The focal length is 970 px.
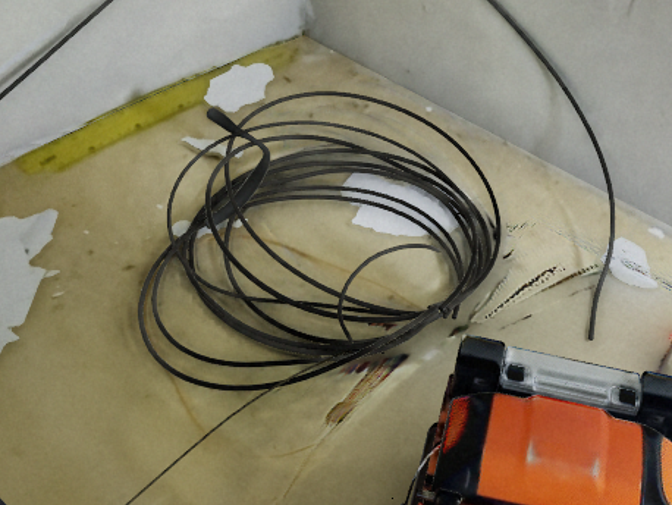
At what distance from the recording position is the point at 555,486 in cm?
47.0

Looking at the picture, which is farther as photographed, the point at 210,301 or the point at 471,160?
the point at 471,160

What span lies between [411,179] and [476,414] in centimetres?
35.4

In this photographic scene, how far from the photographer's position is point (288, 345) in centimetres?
66.9

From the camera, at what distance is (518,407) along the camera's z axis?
50.2 centimetres

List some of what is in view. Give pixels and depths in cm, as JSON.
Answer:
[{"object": "white scrap", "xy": [636, 260], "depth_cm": 77.2}, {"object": "small white paint flake", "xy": [256, 75], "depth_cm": 95.8}]

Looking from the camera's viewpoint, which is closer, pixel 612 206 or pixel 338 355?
pixel 338 355

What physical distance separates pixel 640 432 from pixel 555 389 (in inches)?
1.89

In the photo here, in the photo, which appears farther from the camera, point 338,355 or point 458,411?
point 338,355

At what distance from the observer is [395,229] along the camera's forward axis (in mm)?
788

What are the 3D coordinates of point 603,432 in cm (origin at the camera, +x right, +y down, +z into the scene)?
(13.6, 9.1, 49.0)

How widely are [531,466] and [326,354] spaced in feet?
0.71

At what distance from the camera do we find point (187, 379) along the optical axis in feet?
2.08

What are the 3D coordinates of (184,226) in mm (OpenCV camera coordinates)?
(-121, -20, 779)

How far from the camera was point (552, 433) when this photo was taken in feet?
1.60

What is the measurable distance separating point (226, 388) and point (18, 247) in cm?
23.7

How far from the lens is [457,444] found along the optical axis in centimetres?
49.3

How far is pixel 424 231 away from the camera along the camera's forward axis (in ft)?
2.59
